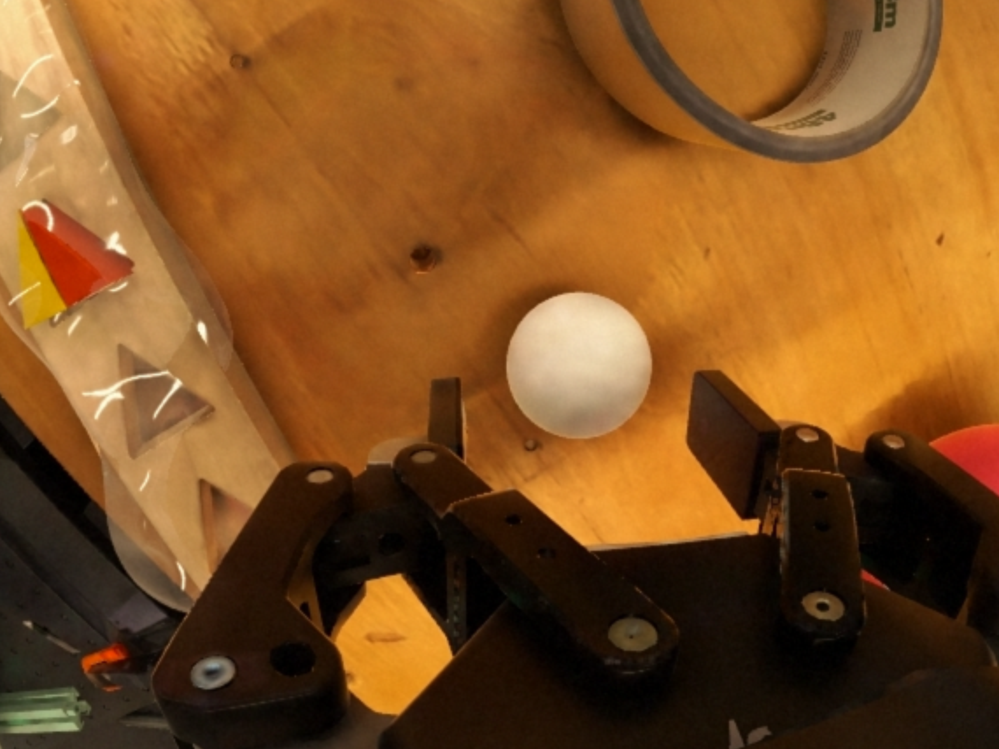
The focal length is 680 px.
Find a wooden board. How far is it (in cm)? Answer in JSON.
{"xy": [86, 283], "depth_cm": 16.3}
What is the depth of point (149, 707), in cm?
42.8
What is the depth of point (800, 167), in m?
0.18
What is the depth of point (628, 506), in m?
0.23
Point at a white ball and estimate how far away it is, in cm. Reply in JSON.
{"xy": [596, 376], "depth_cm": 16.3}
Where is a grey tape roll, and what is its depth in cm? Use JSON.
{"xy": [864, 37], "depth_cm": 14.5}
